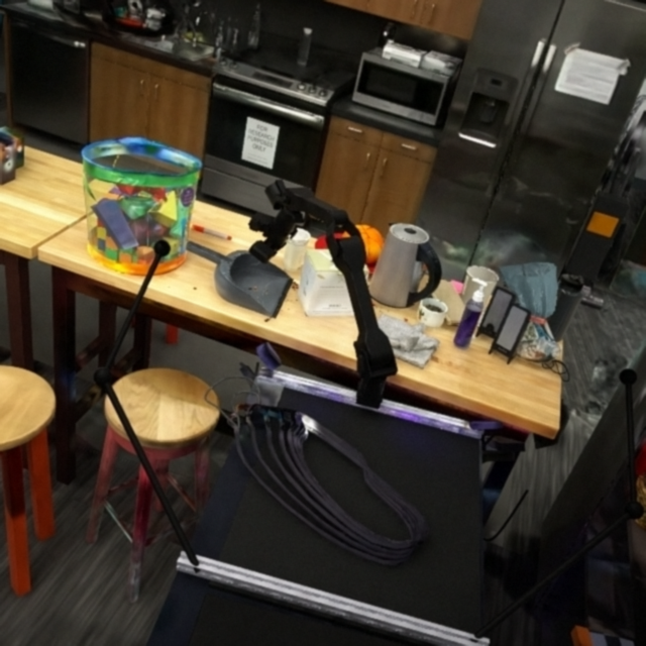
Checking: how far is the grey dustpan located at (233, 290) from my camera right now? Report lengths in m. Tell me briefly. Maybe 1.93 m.
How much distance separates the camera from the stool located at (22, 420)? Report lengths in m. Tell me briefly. Around 1.88 m.
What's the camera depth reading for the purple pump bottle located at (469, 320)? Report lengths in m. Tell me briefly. Roughly 1.93 m.
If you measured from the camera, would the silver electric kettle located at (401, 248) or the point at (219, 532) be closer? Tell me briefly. Pretty sure it's the point at (219, 532).
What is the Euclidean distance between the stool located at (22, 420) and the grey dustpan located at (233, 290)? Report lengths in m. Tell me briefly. I get 0.66 m.
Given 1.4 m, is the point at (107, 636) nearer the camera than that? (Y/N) N.
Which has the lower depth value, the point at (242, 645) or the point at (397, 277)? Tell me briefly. Pretty sure it's the point at (242, 645).
